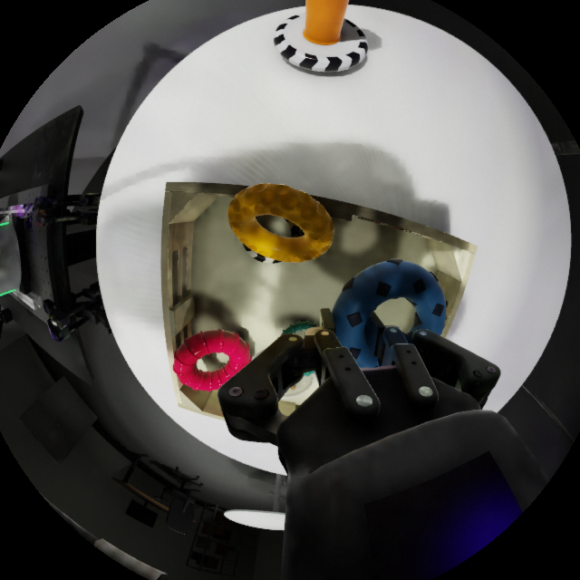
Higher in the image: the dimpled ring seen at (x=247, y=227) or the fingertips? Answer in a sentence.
In the image, the dimpled ring seen at (x=247, y=227) appears higher than the fingertips.

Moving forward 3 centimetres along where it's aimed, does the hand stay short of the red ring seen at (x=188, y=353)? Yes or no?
no

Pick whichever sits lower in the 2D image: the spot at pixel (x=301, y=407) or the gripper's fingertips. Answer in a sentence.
In the 2D image, the spot at pixel (x=301, y=407) appears lower than the gripper's fingertips.

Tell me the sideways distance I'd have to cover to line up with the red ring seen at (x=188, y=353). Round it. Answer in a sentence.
Lining my fingers up with the red ring seen at (x=188, y=353) takes a sideways move of 15 centimetres to the left.

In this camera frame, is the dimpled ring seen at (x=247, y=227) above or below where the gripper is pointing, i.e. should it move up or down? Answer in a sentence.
For pointing at the dimpled ring seen at (x=247, y=227), the required shift in the wrist image is up.

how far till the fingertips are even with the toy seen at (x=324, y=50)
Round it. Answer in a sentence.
Ignoring sideways offset, the toy seen at (x=324, y=50) is ahead of the fingertips along the gripper's pointing direction by 5 centimetres.

